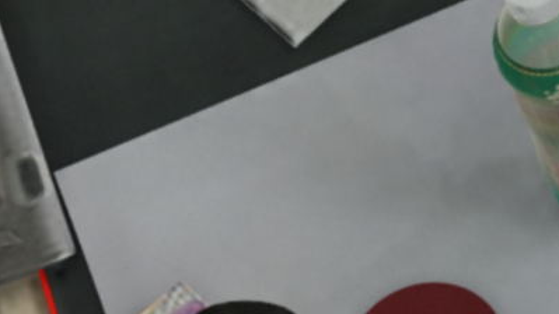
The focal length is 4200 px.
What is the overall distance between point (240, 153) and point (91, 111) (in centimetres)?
9.7

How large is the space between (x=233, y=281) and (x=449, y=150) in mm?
138

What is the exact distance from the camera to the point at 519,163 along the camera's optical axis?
2.288m

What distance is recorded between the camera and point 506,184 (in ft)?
7.494

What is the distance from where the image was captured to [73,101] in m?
2.385

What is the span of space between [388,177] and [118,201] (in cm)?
15.5

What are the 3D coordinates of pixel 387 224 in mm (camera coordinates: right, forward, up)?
(59, 2292, -37)

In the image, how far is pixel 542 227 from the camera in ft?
7.434

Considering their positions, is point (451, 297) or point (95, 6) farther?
point (95, 6)

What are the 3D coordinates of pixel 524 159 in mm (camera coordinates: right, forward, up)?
(134, 2289, -1)

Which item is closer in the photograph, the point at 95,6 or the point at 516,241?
the point at 516,241

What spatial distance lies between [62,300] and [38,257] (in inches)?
1.22

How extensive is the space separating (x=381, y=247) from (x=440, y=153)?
2.49 inches

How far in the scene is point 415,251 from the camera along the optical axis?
2279mm

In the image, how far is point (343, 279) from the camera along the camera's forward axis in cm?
228.3

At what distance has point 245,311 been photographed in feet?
6.104

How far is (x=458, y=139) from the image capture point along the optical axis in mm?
2305

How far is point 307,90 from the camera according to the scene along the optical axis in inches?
92.33

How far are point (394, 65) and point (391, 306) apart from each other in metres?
0.152

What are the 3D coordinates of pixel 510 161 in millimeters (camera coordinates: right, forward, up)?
(126, 2290, -3)
